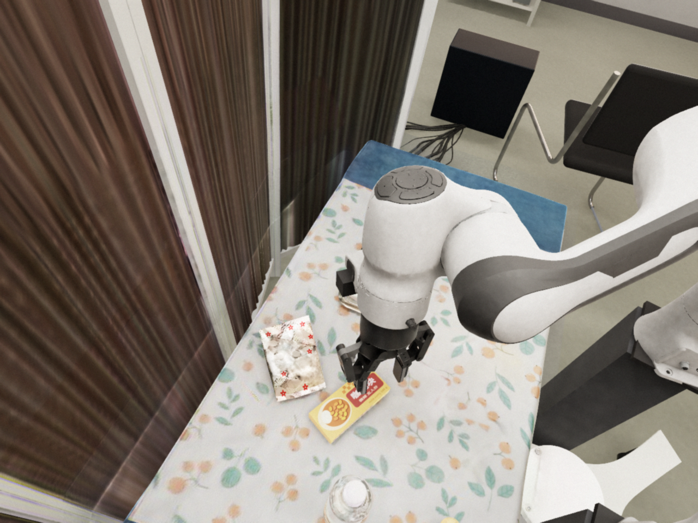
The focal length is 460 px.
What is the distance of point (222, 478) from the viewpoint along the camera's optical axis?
78.8 centimetres

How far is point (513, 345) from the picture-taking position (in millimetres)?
988

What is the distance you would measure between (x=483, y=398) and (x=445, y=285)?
0.882 feet

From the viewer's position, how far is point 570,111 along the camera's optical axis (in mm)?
1932

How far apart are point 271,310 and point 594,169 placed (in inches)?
55.49

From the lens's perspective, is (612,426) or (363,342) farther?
(612,426)

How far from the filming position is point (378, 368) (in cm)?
93.1

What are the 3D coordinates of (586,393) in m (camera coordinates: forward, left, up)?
(1.180, -0.609, -0.338)

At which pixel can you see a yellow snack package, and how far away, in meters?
(343,415), 0.846 meters

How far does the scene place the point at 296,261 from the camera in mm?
1067

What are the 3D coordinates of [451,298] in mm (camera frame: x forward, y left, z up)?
(1046, -234, -84)

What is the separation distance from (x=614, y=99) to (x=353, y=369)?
4.501 feet

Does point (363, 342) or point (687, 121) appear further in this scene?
point (363, 342)

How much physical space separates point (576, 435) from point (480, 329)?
1140 millimetres

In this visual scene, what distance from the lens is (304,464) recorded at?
0.811 m

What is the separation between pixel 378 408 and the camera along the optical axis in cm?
88.2

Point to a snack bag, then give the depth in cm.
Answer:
[292,358], 89.0 cm

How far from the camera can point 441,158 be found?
2.396m

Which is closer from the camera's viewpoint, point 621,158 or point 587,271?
point 587,271
